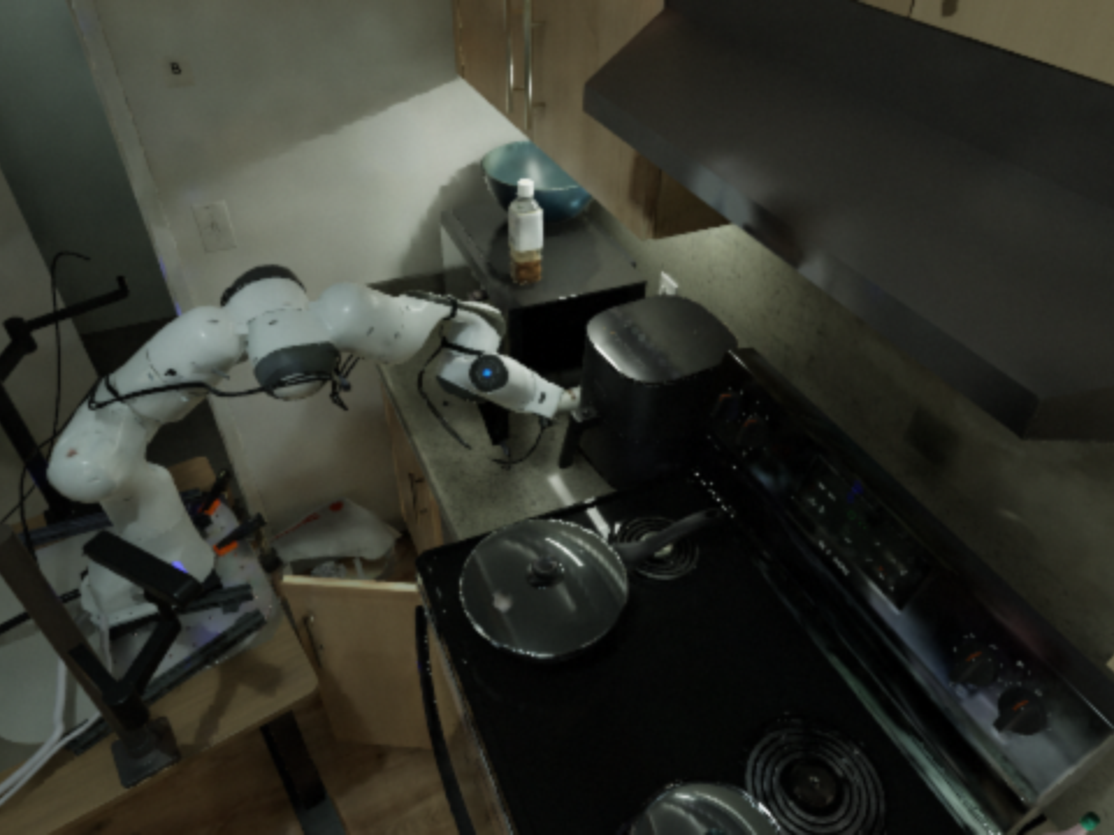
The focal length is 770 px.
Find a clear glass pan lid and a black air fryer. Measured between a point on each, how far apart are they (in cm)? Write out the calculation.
Clear glass pan lid: at (567, 578), depth ≈ 120.0 cm
Black air fryer: at (660, 365), depth ≈ 139.3 cm
Gap across the image ≈ 38.6 cm
Depth gap = 139.3 - 120.0 = 19.3 cm
Straight-line distance = √(gap across the image² + depth gap²) = √(38.6² + 19.3²) = 43.2 cm
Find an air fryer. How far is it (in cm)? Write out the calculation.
Position in the image: (618, 460)
Edge pixels: (568, 426), (675, 465)
Span in the image = √((675 - 568)² + (465 - 426)²) = 114 px
True span ≈ 22.0 cm
Distance from the camera = focal length · true span / span in the image = 770 · 22.0 / 114 = 148.6 cm
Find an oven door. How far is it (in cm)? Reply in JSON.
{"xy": [439, 736], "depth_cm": 118.1}
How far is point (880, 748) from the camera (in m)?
1.11
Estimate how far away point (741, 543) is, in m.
1.38
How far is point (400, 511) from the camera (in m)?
2.50
